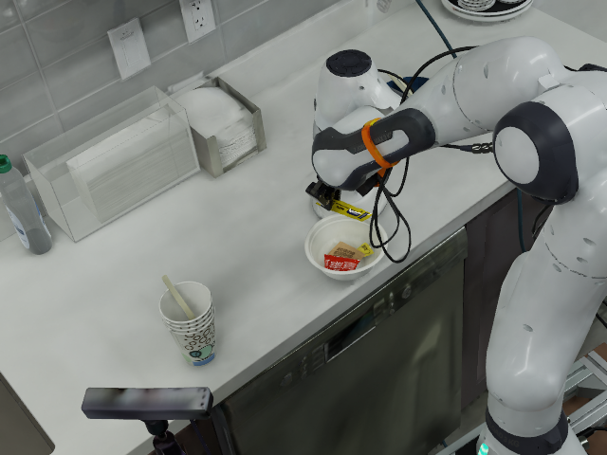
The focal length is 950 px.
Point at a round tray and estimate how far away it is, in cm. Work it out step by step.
Pixel: (487, 14)
Edge pixels: (449, 11), (524, 11)
Span in pixels = 524 − 449 = 75 px
Actual span ≈ 17.6 cm
Distance = focal length × actual span / span in pixels = 950 × 17.6 / 75 = 222.9 cm
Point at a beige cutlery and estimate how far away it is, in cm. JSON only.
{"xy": [190, 312], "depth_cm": 159.4}
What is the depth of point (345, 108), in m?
1.452
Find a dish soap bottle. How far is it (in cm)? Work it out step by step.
Pixel: (19, 207)
Edge pixels: (10, 217), (36, 206)
Span in pixels = √((36 − 10)² + (217 − 206)²) = 28 px
Actual span ≈ 5.5 cm
Distance = focal length × actual span / span in pixels = 950 × 5.5 / 28 = 186.6 cm
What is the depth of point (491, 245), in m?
2.055
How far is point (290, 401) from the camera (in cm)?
178.2
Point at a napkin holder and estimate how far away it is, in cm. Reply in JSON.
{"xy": [211, 157], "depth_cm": 192.7}
